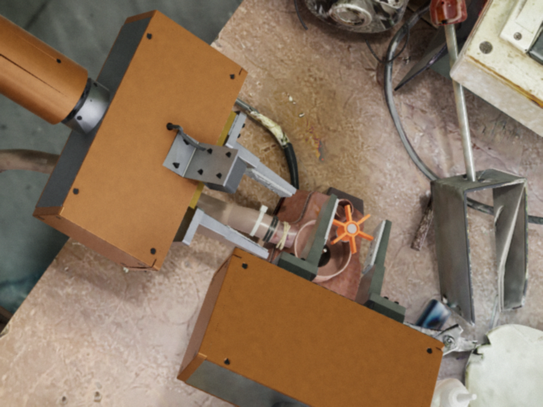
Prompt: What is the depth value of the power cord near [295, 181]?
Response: 114.2 centimetres

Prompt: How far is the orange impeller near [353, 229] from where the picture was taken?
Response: 101.5 centimetres

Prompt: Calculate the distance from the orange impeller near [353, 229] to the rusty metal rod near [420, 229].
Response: 16.0 centimetres

